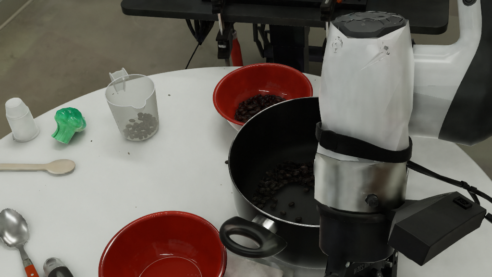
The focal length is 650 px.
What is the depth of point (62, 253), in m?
0.926
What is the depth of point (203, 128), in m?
1.094
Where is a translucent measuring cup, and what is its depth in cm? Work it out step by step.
Pixel: (137, 98)
Edge pixels: (127, 74), (135, 140)
Size in the image = √((135 - 127)² + (140 - 74)²) = 66 px
Real size ≈ 11.1 cm
Distance = focal length · real size / size in the image = 650 · 11.1 / 66 = 109.3 cm
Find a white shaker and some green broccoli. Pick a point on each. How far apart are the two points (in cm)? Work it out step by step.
White shaker: pixel (22, 129), depth ≈ 109.2 cm
Green broccoli: pixel (69, 117), depth ≈ 107.6 cm
Difference in the image plane ≈ 8.6 cm
Depth difference = 109.2 - 107.6 = 1.6 cm
Straight-line distance = √(difference in the image plane² + depth difference²) = √(8.6² + 1.6²) = 8.7 cm
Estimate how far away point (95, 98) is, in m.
1.177
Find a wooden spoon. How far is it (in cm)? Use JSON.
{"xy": [61, 168], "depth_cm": 105.0}
